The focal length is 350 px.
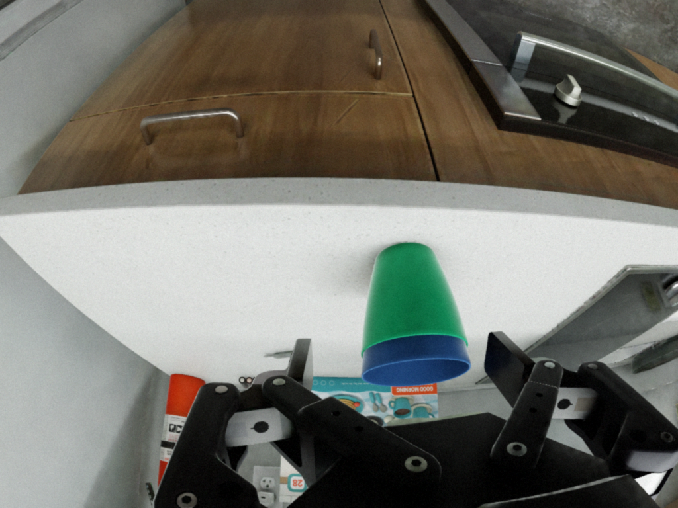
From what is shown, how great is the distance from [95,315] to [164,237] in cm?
27.9

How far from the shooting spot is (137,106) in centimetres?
35.3

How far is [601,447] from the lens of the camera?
0.271 feet

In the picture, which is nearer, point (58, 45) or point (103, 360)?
point (58, 45)

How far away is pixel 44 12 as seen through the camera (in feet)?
0.993

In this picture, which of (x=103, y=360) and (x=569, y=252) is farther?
(x=103, y=360)

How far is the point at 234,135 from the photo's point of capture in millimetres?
309

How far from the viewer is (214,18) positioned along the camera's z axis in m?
0.542

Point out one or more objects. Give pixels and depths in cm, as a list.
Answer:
- wooden cabinet door (296, 60): 40.4 cm
- oven door (511, 24): 50.7 cm
- green cup (421, 294): 22.5 cm
- oven knob (565, 91): 32.9 cm
- blue cup (388, 358): 20.6 cm

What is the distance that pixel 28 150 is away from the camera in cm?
34.0

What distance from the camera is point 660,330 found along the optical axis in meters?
0.521

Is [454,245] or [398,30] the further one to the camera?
[398,30]

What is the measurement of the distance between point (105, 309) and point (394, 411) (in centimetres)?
50.0

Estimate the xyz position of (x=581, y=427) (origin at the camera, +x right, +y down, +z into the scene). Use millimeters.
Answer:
(92, 66, 99)

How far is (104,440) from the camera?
490mm

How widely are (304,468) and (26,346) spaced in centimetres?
50.4

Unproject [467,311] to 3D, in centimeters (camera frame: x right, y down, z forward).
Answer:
(14.6, 6.5, 37.2)

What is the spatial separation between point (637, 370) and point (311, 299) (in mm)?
1022
